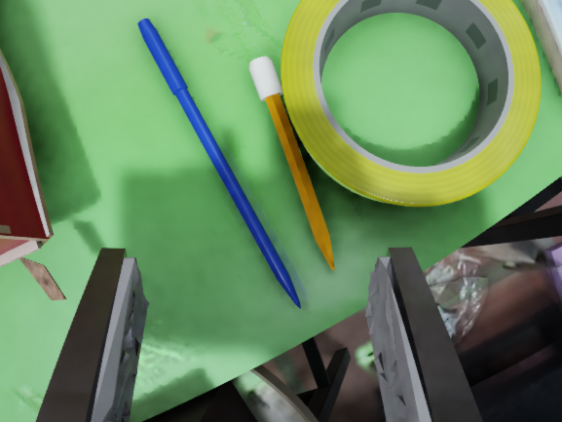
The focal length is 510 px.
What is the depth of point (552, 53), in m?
0.210
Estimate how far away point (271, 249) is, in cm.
23.6
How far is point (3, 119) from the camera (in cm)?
19.8
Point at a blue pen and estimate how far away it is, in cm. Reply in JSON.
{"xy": [217, 159], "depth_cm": 24.0}
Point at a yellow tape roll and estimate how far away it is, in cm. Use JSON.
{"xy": [489, 48], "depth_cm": 20.0}
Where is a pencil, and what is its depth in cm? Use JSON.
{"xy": [266, 72], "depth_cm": 23.2}
